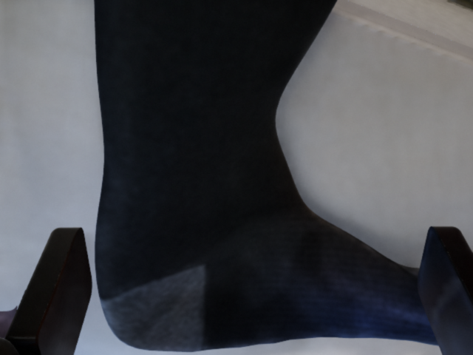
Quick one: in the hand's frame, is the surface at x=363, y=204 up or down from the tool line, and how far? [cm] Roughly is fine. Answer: down: 4 cm
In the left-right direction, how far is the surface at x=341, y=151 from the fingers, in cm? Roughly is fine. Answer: right: 4 cm
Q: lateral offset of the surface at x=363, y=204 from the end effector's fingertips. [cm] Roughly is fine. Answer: right: 5 cm
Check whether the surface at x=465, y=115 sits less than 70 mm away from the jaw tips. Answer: no
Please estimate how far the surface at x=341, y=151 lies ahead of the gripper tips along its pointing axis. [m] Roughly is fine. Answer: 0.07 m
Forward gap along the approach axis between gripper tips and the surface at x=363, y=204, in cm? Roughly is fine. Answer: 7 cm
